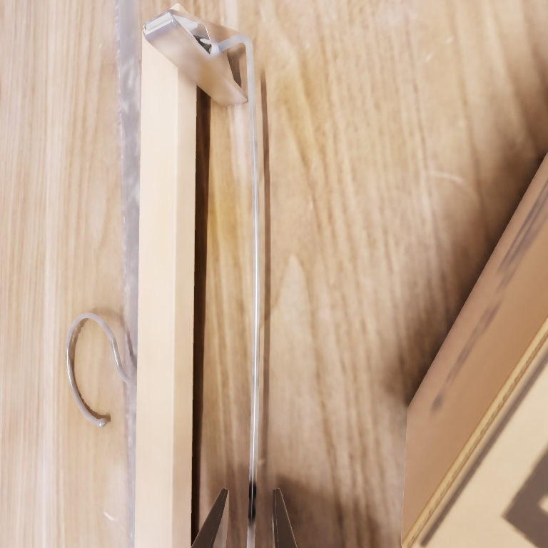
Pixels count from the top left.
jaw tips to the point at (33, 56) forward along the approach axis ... 0.112 metres
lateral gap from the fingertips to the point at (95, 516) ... Left 0.099 metres
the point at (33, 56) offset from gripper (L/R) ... Left 0.194 metres
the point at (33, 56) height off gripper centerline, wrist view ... Up 0.283 metres
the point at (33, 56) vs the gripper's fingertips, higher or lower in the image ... Higher
